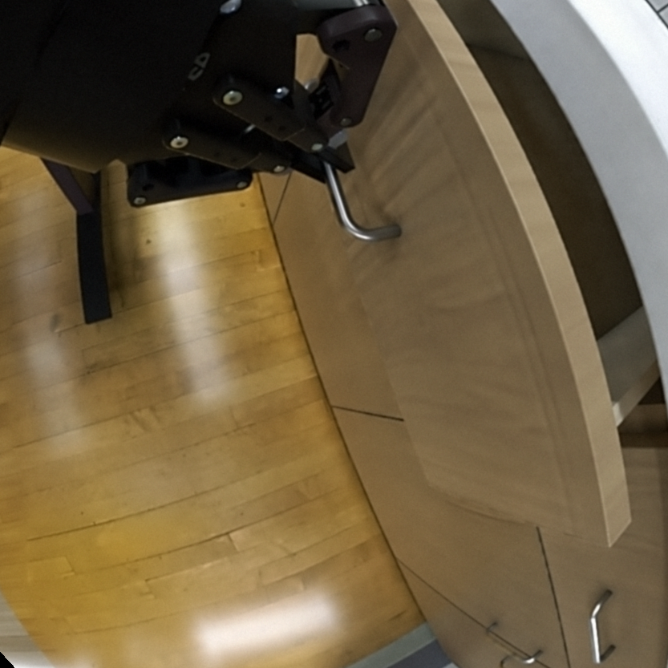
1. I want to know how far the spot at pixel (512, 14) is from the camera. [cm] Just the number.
11.5
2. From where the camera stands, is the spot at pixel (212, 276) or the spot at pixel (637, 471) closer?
spot at pixel (637, 471)
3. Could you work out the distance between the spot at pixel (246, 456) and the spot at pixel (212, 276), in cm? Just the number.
44.0
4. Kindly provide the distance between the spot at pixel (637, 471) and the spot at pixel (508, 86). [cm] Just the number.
38.9
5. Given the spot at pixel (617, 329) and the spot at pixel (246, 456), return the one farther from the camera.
spot at pixel (246, 456)
